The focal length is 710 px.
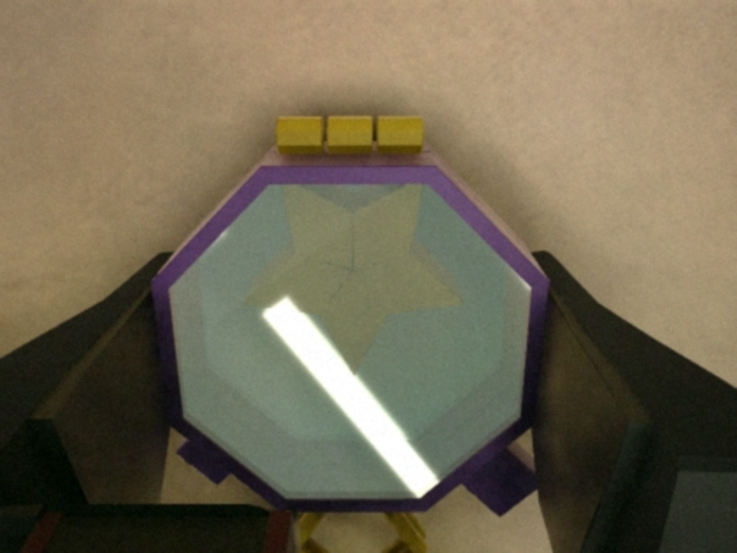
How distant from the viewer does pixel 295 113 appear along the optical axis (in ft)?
0.513

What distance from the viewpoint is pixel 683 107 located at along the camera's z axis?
0.156m

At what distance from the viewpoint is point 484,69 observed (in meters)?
0.153

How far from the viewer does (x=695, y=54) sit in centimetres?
15.2

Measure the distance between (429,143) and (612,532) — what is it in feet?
0.289

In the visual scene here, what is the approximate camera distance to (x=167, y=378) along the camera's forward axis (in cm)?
14.7

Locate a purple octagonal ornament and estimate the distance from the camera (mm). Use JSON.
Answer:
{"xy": [300, 324], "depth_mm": 144}

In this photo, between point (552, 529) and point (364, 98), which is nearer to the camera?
point (552, 529)

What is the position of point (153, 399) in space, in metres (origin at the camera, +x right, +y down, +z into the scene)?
(-0.043, 0.025, 0.142)

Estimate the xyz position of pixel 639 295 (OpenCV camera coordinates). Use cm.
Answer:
(6.7, 0.5, 17.4)

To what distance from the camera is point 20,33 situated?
0.491 feet

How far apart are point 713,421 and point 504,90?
0.276ft

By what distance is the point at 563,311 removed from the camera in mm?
133

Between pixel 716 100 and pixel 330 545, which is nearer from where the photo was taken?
pixel 716 100

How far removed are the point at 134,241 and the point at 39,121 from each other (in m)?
0.033

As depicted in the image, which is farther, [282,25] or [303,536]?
[303,536]

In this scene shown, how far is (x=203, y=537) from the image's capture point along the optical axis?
0.082 metres
